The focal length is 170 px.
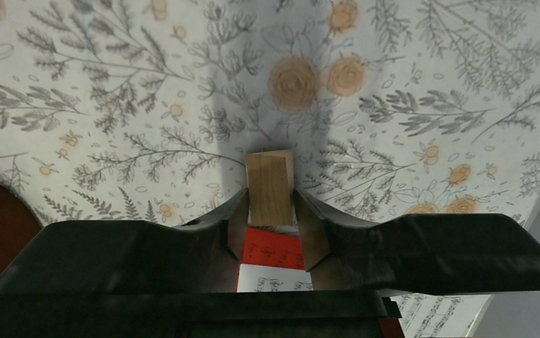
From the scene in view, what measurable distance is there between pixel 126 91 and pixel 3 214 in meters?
0.156

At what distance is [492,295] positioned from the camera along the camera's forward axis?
222 millimetres

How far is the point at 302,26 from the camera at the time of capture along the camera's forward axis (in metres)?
0.121

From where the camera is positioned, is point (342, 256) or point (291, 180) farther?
point (291, 180)

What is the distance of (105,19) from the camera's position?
118 millimetres

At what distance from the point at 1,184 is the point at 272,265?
0.873ft

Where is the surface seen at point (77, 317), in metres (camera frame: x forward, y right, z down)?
(0.022, -0.026, 0.020)

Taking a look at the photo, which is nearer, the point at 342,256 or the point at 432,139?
the point at 342,256

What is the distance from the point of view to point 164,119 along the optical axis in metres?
0.139

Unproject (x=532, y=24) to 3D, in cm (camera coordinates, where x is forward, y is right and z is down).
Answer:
(12.2, 19.2, -10.5)

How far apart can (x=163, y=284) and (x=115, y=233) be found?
1.6cm

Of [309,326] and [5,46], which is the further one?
[5,46]

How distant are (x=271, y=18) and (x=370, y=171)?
0.147m

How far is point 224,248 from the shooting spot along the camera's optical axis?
80 mm

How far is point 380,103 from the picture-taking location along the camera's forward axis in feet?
0.449

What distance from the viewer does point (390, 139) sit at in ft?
0.478

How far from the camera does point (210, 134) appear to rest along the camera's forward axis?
0.143m

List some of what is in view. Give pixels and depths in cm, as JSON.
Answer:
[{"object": "thick wooden block", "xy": [268, 209], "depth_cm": 13.6}]
